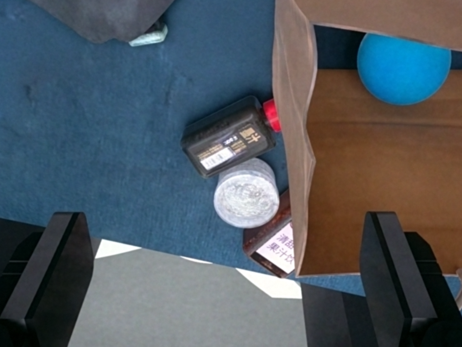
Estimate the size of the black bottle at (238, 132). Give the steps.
True size: about 7.5 cm
Edge pixels: (187, 158), (267, 118)
Size in the image = sqrt((267 - 187)^2 + (158 - 118)^2) = 89 px
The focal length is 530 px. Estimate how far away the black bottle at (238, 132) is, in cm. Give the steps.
Depth = focal length * true size / size in the image = 530 * 7.5 / 89 = 44.7 cm
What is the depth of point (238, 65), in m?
0.440
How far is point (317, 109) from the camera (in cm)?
37.9
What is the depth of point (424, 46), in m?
0.338
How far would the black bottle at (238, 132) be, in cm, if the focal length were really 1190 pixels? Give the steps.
Depth = focal length * true size / size in the image = 1190 * 7.5 / 89 = 100.3 cm
